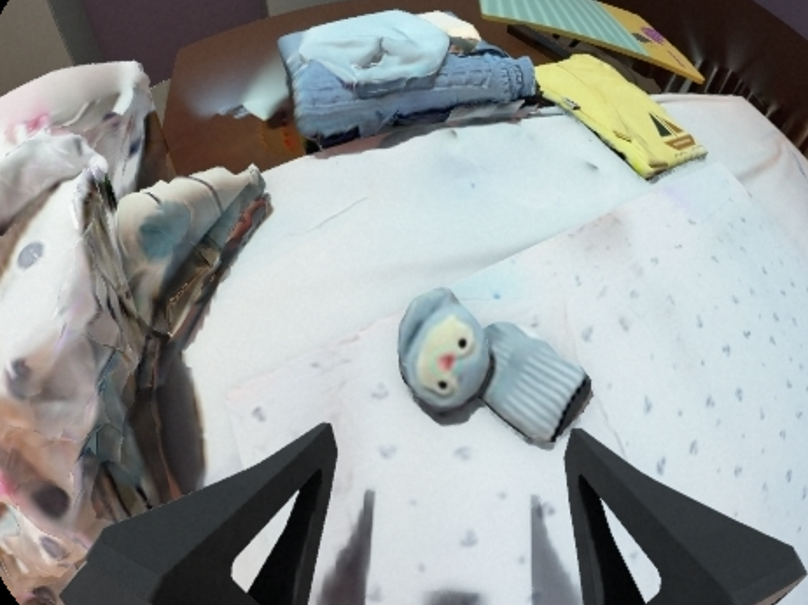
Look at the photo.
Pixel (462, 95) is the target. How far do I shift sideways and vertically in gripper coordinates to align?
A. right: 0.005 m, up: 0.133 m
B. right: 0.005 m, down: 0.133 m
A
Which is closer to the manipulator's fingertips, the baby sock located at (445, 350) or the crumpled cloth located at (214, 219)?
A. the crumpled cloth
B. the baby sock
B
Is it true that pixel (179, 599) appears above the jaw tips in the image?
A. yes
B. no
B
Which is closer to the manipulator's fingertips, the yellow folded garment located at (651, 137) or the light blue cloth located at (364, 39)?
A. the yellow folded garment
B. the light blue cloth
B
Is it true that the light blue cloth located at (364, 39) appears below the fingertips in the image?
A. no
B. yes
A
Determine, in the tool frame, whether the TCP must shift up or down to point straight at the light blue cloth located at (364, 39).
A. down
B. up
B
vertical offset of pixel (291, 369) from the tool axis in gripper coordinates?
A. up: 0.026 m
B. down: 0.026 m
B
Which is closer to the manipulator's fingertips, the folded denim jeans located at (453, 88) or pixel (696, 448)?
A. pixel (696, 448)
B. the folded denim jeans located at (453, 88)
A
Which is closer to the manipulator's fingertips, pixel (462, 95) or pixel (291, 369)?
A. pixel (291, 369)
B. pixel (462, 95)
A
